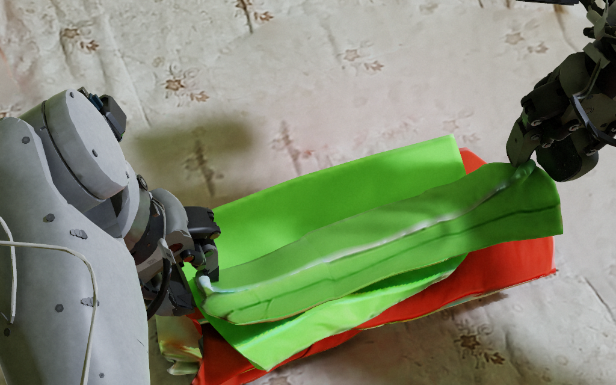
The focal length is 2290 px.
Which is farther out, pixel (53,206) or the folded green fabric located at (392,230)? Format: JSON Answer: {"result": "folded green fabric located at (392,230)"}
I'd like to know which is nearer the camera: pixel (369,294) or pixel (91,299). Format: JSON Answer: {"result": "pixel (91,299)"}
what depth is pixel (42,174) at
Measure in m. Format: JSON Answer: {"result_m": 1.45}
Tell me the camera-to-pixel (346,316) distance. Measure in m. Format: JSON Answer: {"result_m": 1.77}
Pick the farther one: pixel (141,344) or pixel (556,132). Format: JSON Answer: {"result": "pixel (556,132)"}
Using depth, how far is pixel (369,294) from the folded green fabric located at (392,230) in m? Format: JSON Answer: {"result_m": 0.07}
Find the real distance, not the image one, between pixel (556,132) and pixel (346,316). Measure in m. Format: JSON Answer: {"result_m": 0.22}
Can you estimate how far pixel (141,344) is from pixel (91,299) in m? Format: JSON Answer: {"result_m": 0.05}
